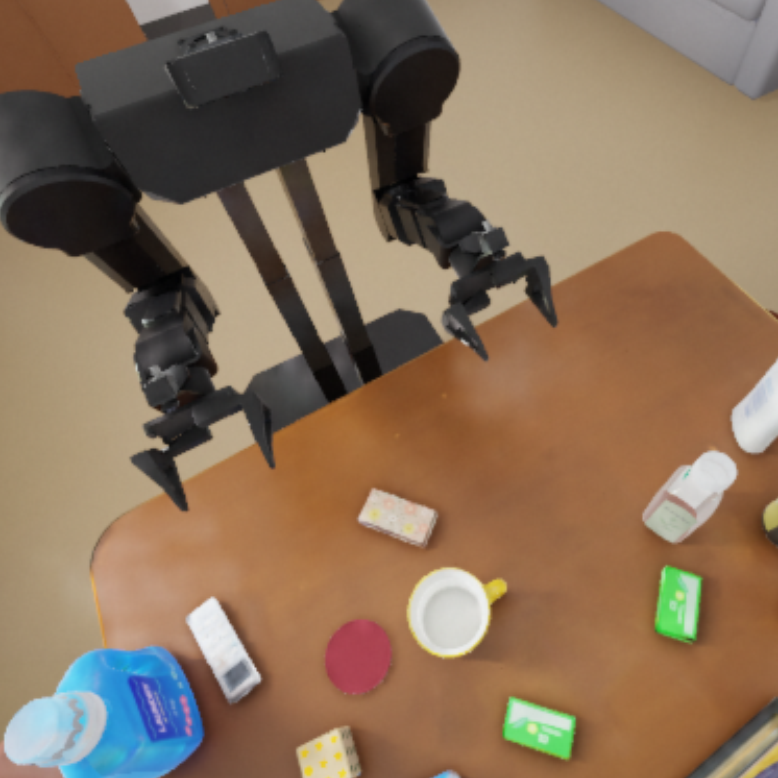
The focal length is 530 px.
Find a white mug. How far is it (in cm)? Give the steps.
Position in the image: (449, 618)
Edges: (413, 591), (487, 627)
Span in pixels = sqrt((487 - 413)^2 + (627 - 591)^2) = 82 px
True span ≈ 10.2 cm
Depth = focal length * true span / span in pixels = 530 * 10.2 / 82 = 65.9 cm
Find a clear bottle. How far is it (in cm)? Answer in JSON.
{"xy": [681, 518], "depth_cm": 68.3}
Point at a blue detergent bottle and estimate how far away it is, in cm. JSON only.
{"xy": [128, 695], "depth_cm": 59.1}
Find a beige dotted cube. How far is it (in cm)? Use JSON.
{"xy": [324, 756], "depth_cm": 61.5}
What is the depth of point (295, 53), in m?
0.54
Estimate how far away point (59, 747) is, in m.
0.49
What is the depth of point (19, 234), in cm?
53.7
